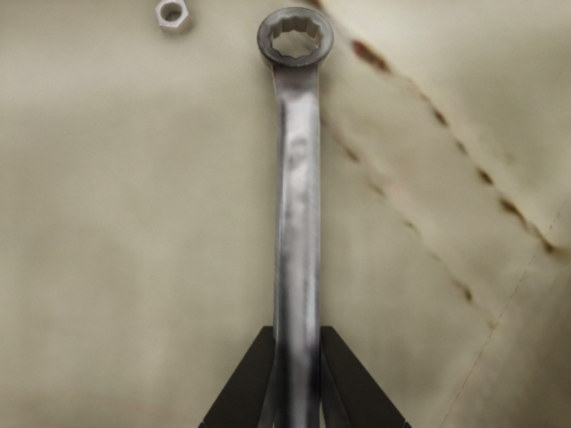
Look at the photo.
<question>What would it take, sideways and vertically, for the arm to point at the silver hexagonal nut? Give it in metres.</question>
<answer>Adjust 0.038 metres to the left and 0.095 metres up.</answer>
